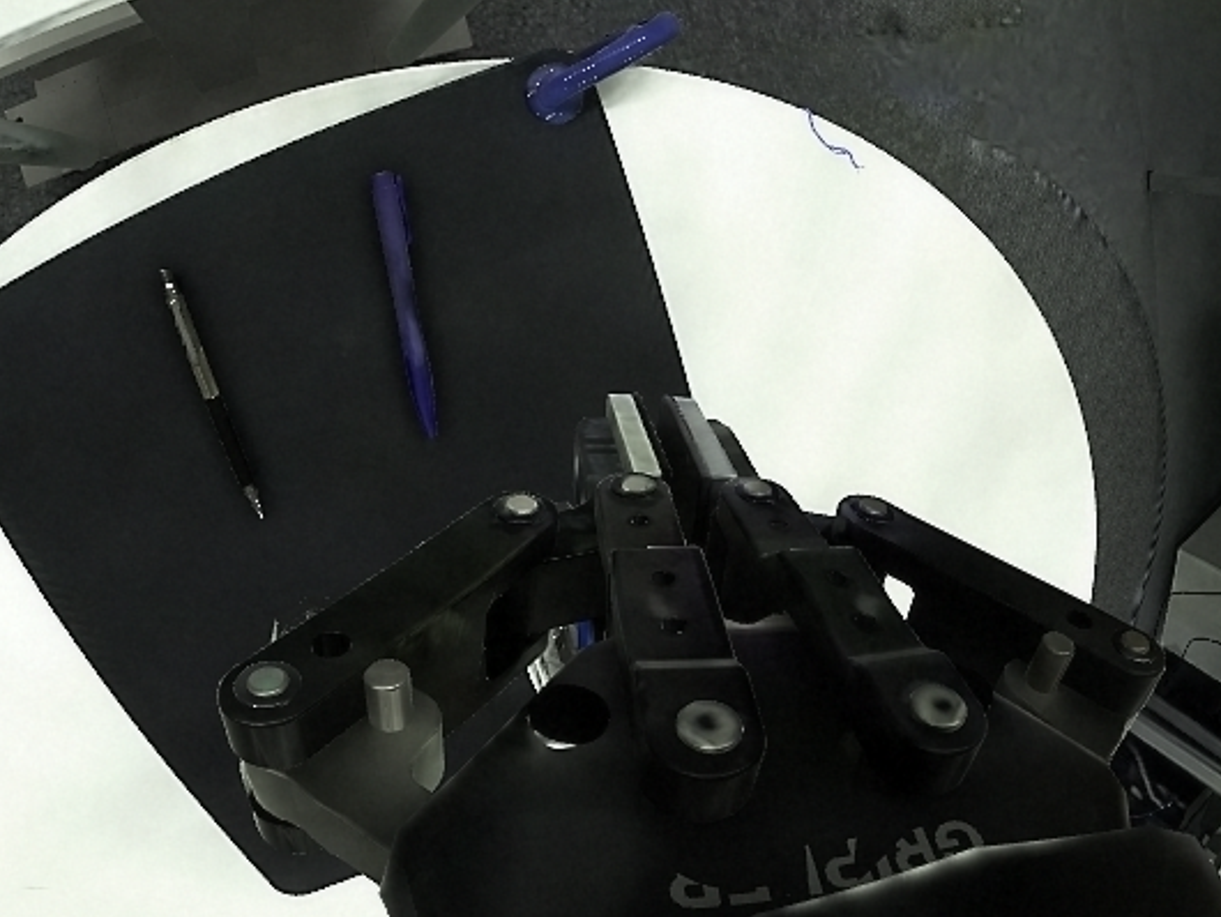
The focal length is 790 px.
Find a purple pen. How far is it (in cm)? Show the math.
Pixel: (392, 222)
Opposite edges: (384, 172), (429, 439)
Size in pixels = sqrt((429 - 384)^2 + (439 - 172)^2) = 271 px
Actual size ≈ 13.2 cm
Depth = focal length * actual size / size in pixels = 790 * 13.2 / 271 = 38.5 cm
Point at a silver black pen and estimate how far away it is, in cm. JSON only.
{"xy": [213, 399], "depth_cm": 35.8}
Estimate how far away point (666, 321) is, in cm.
41.8
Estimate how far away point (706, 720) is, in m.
0.068
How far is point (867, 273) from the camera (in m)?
0.446
